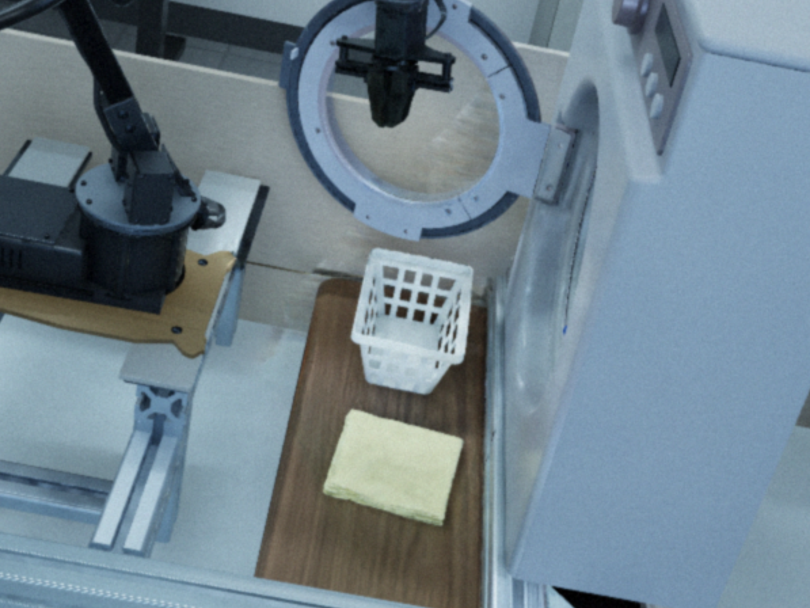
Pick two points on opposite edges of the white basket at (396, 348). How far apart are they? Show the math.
Physical size ≈ 10.3 cm
Edges: (355, 312), (466, 333)
Size in the image = √((466 − 355)² + (333 − 312)²) = 113 px
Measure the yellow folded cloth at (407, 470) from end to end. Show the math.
Physical size ≈ 10.1 cm
Edges: (335, 451), (451, 482)
Size in the image = √((451 − 335)² + (482 − 451)²) = 120 px
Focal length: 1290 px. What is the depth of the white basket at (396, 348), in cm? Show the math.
Distance = focal length × physical size / size in the image = 1290 × 10.3 / 113 = 117.6 cm
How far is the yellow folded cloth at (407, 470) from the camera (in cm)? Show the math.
Distance = focal length × physical size / size in the image = 1290 × 10.1 / 120 = 108.6 cm
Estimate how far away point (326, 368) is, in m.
1.189
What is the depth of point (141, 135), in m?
1.001
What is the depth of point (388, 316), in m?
1.274
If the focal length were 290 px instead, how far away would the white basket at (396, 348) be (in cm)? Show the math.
Distance = focal length × physical size / size in the image = 290 × 10.3 / 113 = 26.4 cm
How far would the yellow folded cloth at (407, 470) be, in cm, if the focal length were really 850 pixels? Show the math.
Distance = focal length × physical size / size in the image = 850 × 10.1 / 120 = 71.5 cm
